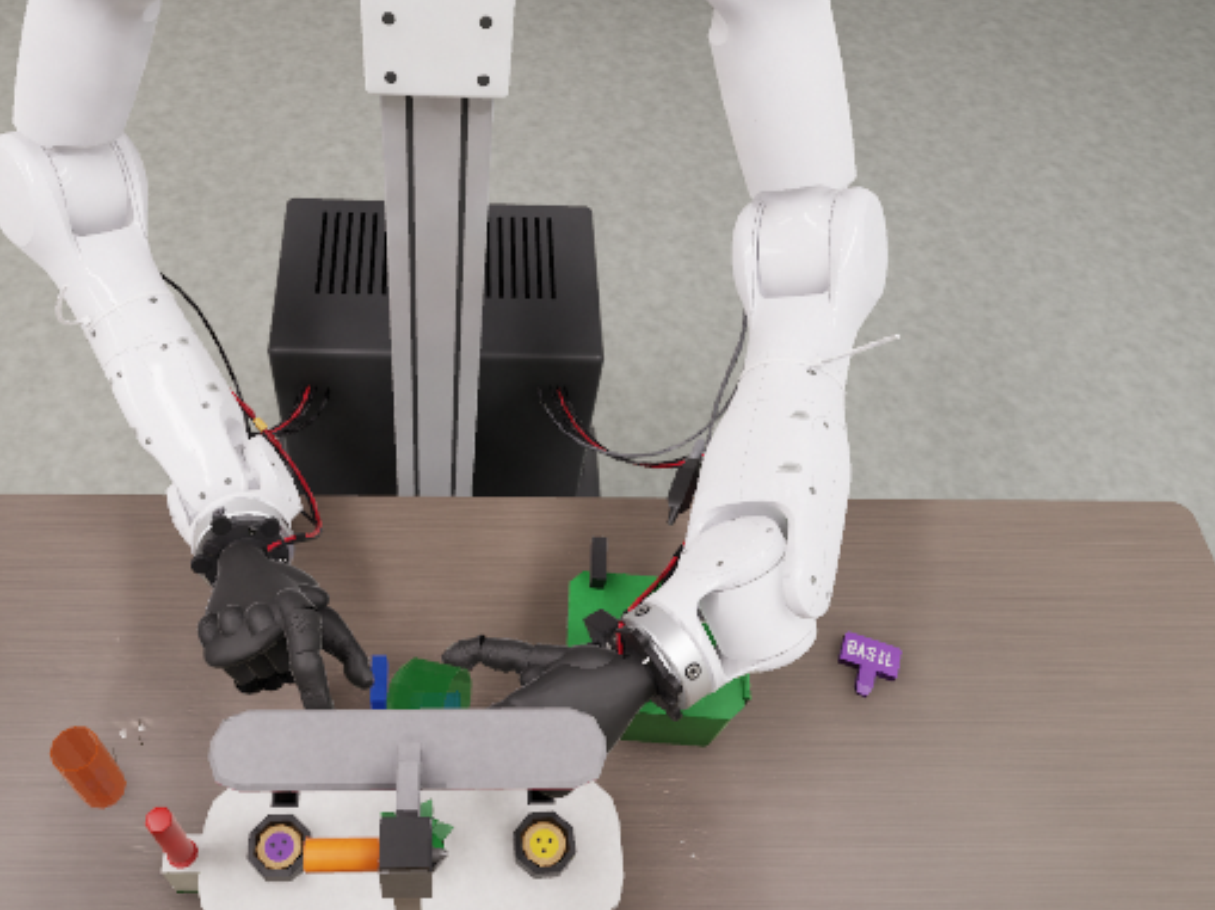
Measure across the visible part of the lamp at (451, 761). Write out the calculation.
Physical size: about 23.1 cm
Endpoints: (210, 764), (603, 760)
Size in the image = sqrt((603 - 210)^2 + (764 - 760)^2) = 393 px
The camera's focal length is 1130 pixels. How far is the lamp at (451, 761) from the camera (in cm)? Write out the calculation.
Depth = focal length * physical size / size in the image = 1130 * 23.1 / 393 = 66.4 cm
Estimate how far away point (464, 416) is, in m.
1.24
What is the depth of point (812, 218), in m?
0.91
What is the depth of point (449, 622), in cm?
103.8
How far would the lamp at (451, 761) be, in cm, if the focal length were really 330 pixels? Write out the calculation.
Depth = focal length * physical size / size in the image = 330 * 23.1 / 393 = 19.4 cm
